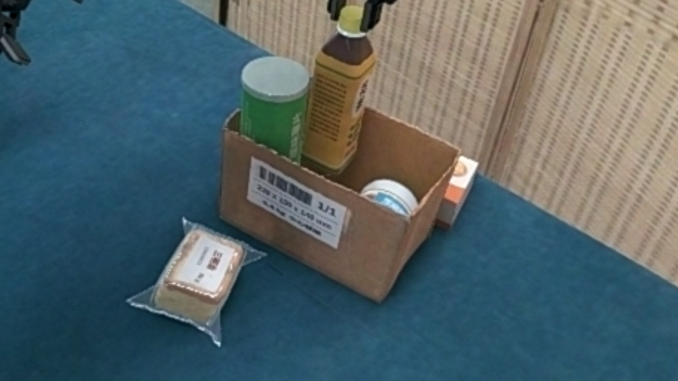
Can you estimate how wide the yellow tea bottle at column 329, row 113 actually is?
~7 cm
